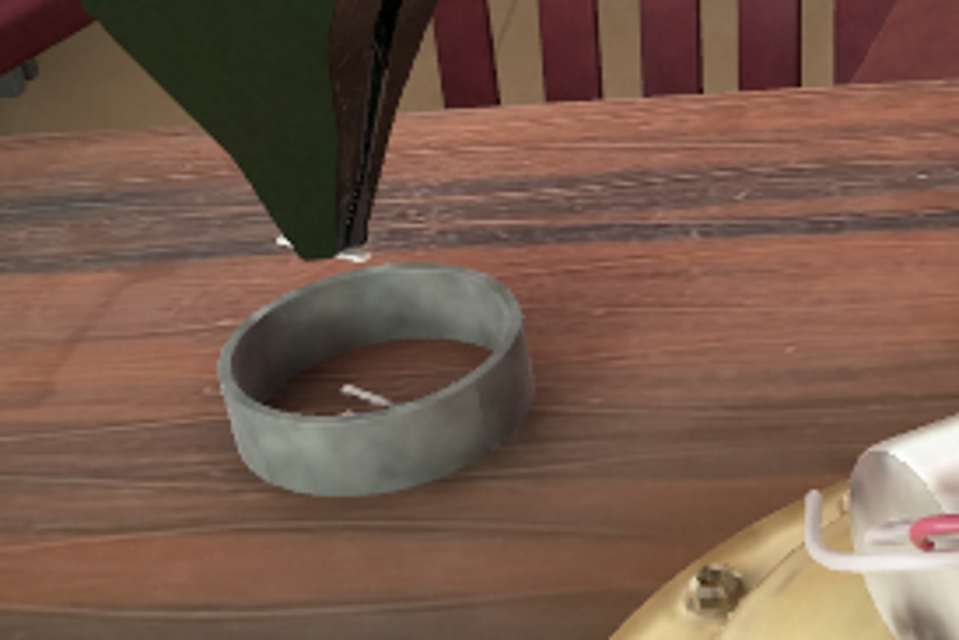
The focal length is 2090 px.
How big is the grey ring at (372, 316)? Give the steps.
True size ≈ 6.7 cm
Opposite edges: (231, 416), (526, 342)
Size in the image = sqrt((526 - 231)^2 + (416 - 342)^2) = 304 px
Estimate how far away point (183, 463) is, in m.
0.48
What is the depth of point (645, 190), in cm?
57.4
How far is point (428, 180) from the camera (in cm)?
59.5
